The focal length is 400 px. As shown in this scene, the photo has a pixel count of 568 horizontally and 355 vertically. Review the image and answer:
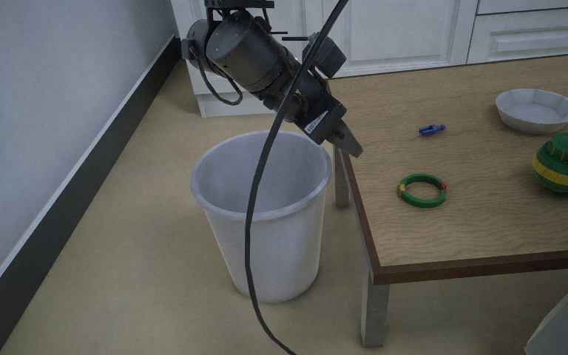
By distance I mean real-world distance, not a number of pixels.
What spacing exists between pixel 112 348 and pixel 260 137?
44.4cm

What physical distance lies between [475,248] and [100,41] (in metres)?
1.08

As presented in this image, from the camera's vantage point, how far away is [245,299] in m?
0.73

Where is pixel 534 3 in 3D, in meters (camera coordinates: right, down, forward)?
(0.636, -0.442, 1.012)

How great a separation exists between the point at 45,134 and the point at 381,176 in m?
0.73

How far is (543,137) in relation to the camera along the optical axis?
21.38 inches

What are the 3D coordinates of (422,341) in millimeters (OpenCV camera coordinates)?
(222, 262, 637)

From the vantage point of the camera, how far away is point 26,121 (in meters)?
0.80

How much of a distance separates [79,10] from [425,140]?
0.92 meters

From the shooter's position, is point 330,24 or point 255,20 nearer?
point 330,24

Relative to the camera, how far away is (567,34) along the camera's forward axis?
1066 mm

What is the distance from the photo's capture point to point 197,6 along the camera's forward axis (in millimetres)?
1061

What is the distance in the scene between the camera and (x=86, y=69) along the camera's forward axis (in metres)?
1.02

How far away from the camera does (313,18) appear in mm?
1063

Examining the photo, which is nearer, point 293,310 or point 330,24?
point 330,24

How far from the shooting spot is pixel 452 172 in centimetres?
50.4

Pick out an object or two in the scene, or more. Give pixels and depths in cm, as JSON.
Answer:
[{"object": "ring", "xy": [417, 201], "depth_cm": 45.5}, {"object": "green ornament", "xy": [550, 170], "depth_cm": 43.3}, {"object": "dish", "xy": [518, 106], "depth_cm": 59.8}]

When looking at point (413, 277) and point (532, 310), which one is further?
point (532, 310)
